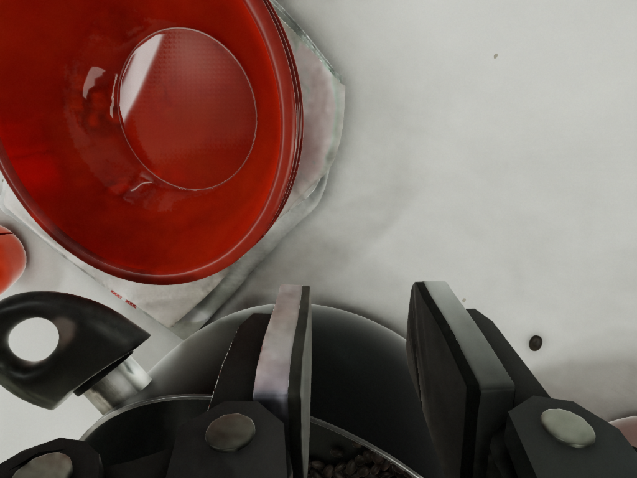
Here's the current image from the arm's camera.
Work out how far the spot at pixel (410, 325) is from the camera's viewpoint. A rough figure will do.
Roughly 9 centimeters
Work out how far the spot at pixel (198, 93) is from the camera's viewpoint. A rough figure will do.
Roughly 22 centimeters
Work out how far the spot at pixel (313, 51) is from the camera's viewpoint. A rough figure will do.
Roughly 20 centimeters
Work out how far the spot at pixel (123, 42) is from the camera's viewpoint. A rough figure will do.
Roughly 22 centimeters
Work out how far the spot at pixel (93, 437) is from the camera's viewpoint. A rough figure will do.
Roughly 22 centimeters
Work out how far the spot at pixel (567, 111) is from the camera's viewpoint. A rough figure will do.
Roughly 20 centimeters
